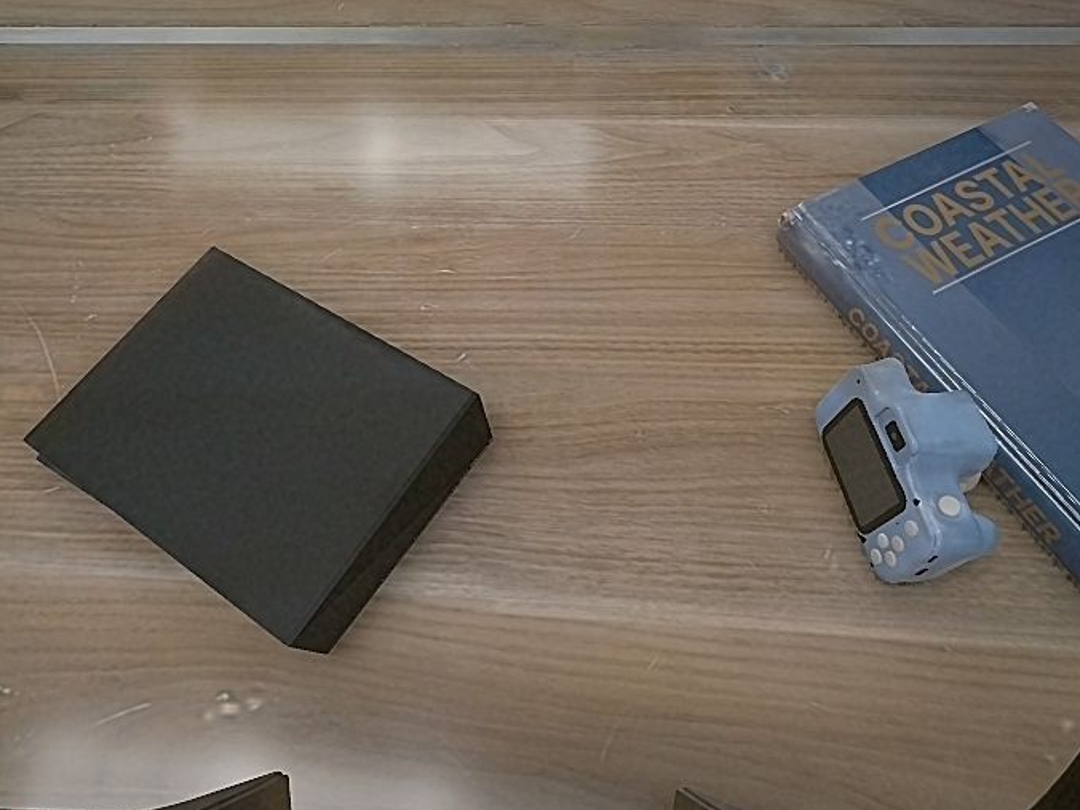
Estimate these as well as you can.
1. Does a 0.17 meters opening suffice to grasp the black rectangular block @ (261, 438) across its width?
yes
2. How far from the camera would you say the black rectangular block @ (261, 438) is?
0.325 meters
